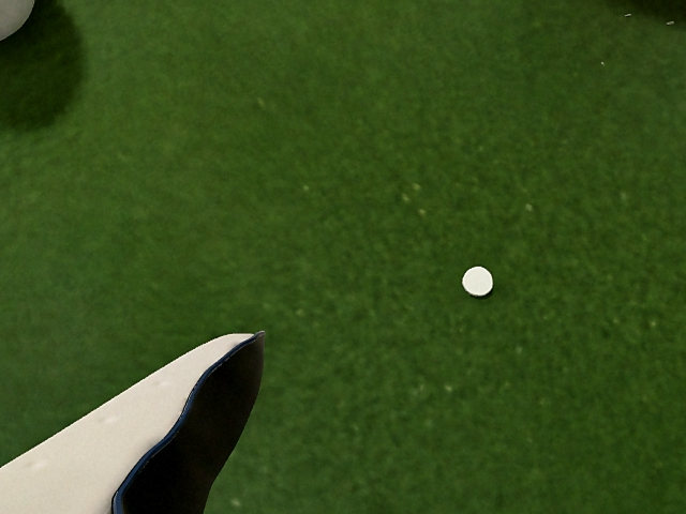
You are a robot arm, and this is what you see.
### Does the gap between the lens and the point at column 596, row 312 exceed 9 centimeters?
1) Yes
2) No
1)

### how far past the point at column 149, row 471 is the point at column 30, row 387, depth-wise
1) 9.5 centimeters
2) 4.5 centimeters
1)

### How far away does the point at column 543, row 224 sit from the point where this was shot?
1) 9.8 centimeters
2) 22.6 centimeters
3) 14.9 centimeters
3)

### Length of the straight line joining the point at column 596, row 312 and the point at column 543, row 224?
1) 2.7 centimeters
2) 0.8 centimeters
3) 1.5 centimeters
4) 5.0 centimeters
1)

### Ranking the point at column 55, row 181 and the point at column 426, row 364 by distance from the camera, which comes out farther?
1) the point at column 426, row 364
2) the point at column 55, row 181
2)

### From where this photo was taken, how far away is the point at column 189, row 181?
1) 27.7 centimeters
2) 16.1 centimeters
2)

